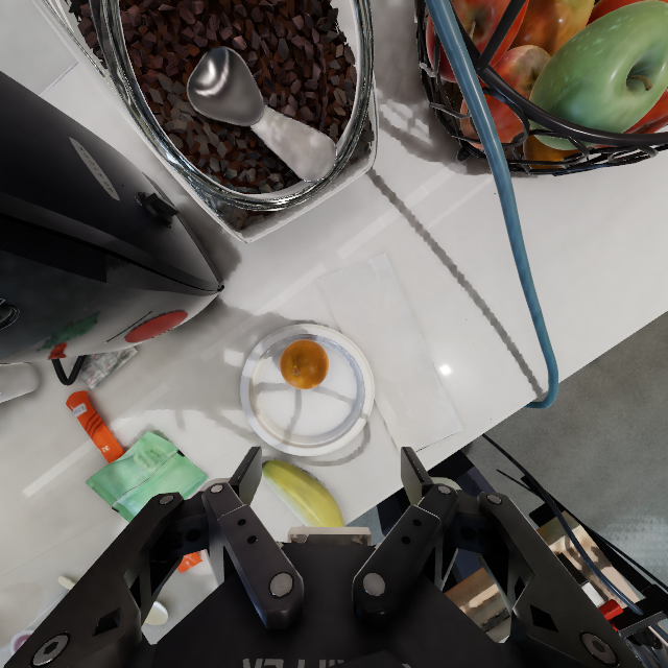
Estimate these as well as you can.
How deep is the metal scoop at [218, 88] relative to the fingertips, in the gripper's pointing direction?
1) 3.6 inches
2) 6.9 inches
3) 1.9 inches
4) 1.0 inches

4)

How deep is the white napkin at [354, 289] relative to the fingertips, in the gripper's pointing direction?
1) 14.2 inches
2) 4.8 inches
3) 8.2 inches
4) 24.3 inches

2)

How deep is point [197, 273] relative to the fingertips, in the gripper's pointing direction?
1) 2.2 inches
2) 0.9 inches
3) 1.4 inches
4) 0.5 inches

1)

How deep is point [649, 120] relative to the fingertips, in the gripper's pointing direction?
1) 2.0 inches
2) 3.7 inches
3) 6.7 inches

1)

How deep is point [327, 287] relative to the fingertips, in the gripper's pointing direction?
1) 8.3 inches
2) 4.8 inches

2)

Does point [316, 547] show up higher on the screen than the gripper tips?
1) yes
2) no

2)

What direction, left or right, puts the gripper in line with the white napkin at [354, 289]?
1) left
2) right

2)

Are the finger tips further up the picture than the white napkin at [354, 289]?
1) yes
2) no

2)

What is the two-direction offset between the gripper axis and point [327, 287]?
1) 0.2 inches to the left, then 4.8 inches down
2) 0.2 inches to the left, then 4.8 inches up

2)

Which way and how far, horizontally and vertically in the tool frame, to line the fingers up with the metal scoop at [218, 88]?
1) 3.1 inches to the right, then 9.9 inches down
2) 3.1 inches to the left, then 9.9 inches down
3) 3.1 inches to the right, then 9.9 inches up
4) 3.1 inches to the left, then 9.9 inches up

4)

